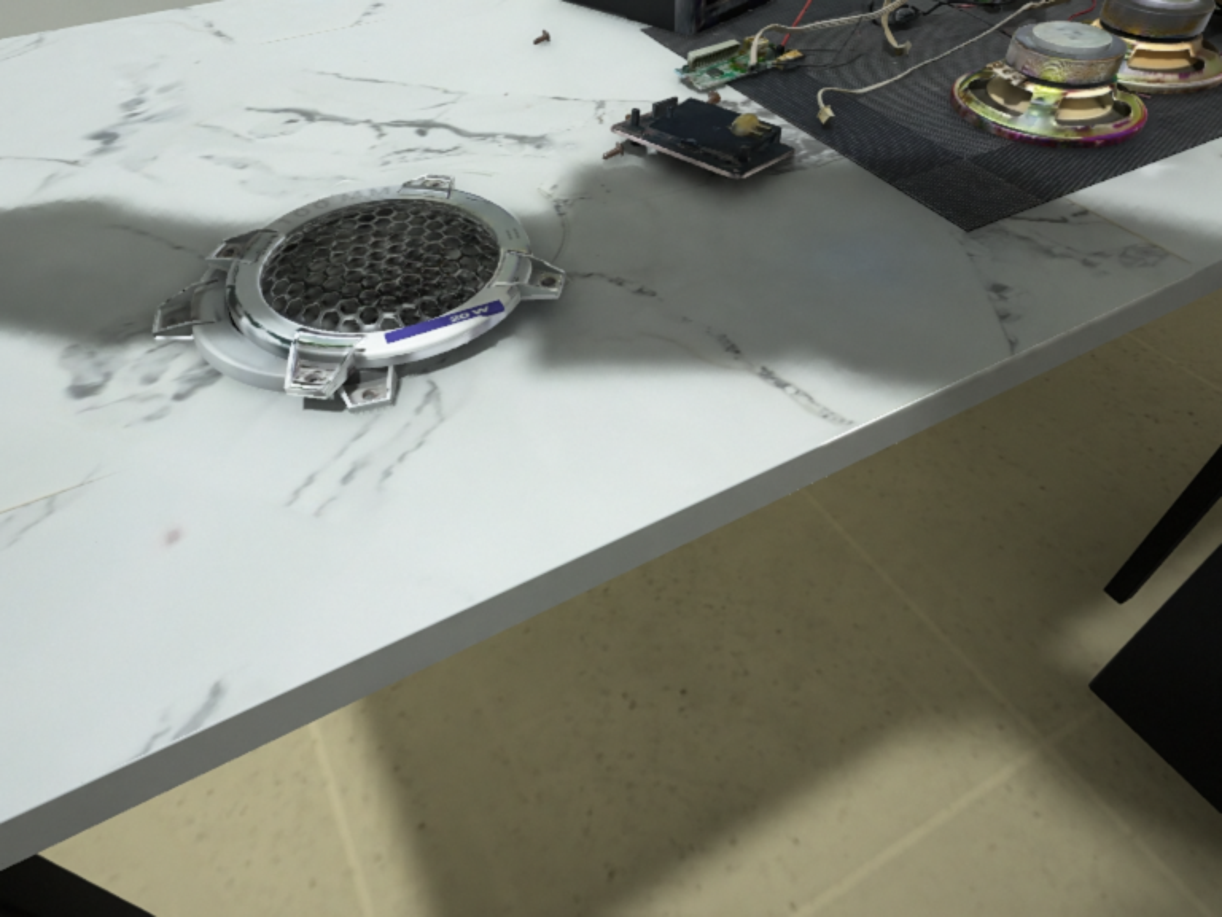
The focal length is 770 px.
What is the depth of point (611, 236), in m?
0.32
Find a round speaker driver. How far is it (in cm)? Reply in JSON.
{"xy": [1031, 91], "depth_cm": 36.4}
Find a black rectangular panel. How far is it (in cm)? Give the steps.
Position in the image: (727, 134)
Edges: (631, 108), (781, 159)
Size in pixels = sqrt((781 - 631)^2 + (159 - 108)^2) = 158 px
Actual size: about 7.4 cm
Depth = focal length * actual size / size in pixels = 770 * 7.4 / 158 = 36.1 cm
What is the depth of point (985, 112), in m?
0.37
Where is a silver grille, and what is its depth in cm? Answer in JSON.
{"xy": [209, 331], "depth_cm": 26.9}
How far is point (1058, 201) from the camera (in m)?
0.33
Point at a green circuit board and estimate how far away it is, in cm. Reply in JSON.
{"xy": [729, 61], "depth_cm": 42.7}
